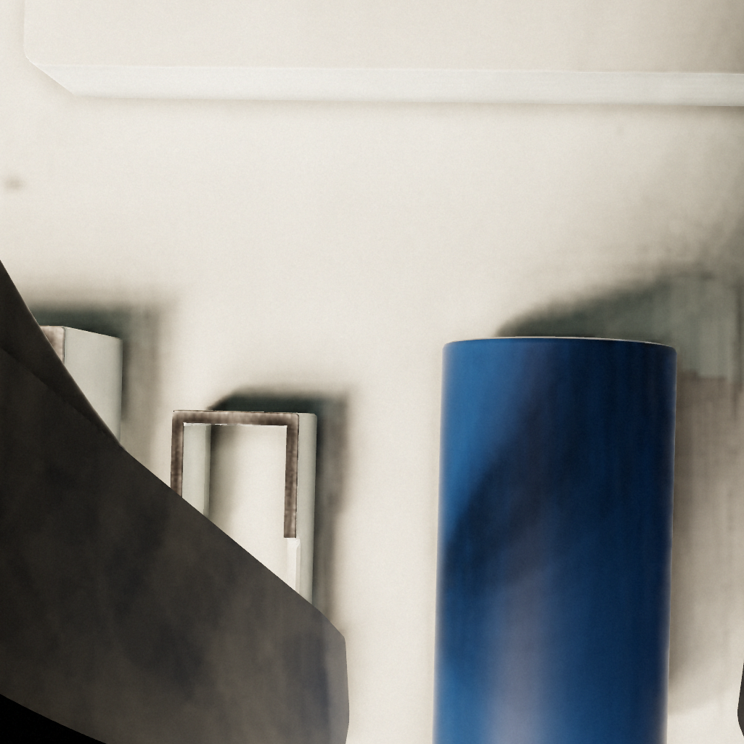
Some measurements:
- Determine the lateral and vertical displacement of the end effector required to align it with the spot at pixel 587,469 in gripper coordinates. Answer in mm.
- Move the gripper 6mm right and 19mm up.
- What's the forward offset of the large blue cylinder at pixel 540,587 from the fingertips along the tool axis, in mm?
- Looks like 10mm.
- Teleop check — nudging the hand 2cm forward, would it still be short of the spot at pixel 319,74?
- Yes.
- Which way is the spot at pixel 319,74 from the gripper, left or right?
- Pretty sure it's left.
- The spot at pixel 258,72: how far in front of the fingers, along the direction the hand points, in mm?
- The spot at pixel 258,72: 57mm.
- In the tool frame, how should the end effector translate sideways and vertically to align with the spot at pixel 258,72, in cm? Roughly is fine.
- The gripper should go 4cm left and 6cm up.
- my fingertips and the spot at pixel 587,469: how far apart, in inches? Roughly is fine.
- roughly 1in
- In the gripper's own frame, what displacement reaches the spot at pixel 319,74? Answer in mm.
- It's 30mm left, 63mm up and 58mm forward in the gripper's frame.
